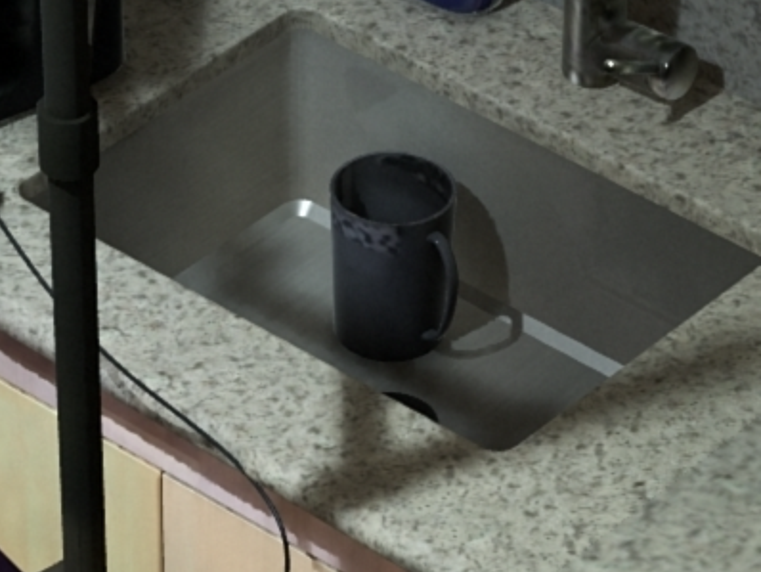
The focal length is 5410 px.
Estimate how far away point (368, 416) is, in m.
4.262
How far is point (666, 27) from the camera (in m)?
4.610
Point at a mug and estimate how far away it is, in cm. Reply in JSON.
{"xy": [377, 301], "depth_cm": 462.4}
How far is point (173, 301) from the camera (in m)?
4.384
